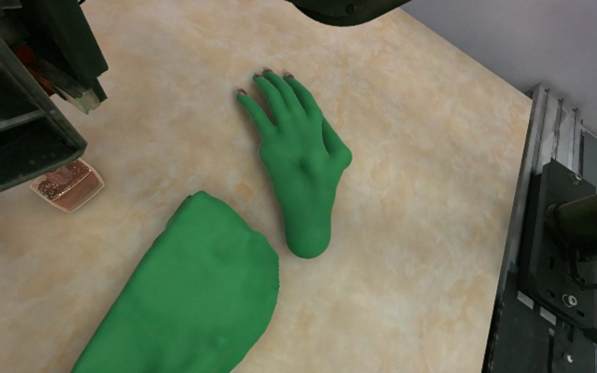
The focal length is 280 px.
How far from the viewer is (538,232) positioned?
32.2 centimetres

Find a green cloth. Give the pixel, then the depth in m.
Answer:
(191, 317), 0.164 m

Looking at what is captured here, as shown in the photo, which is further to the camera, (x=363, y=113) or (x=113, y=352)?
(x=363, y=113)

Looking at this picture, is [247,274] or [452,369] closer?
[247,274]

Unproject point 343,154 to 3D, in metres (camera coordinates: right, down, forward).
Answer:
(0.044, -0.031, 0.274)

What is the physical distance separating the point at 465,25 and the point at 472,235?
1.306ft

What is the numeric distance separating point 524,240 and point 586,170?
20.2 cm

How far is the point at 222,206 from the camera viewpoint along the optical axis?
0.626 ft

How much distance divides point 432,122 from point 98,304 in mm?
408

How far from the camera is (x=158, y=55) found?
30.1 cm

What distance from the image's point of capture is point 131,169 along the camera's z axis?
0.808 feet

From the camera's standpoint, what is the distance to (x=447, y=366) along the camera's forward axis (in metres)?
0.25

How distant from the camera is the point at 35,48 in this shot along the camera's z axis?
0.10m

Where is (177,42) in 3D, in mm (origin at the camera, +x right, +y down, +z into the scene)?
(-136, -162, 316)

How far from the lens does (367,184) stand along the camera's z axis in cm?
31.0

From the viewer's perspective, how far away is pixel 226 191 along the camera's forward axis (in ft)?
0.86

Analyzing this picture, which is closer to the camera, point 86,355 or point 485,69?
point 86,355

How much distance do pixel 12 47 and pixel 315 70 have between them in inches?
12.12
